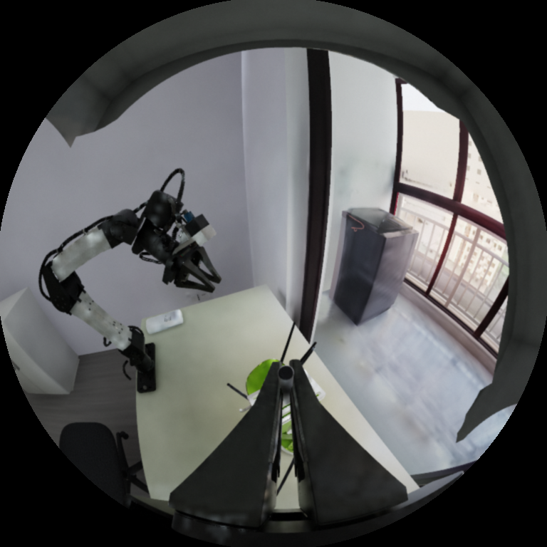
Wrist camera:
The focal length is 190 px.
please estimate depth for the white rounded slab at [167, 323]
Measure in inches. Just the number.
25.5
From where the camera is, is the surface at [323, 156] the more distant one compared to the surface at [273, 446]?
yep
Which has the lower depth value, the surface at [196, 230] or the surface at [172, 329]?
surface at [196, 230]
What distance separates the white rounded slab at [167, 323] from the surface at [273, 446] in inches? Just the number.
29.6
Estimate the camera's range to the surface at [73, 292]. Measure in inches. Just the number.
10.9
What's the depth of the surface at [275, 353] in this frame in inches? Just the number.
22.7
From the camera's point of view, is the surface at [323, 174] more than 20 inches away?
yep
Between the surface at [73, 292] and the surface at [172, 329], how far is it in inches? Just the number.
16.6
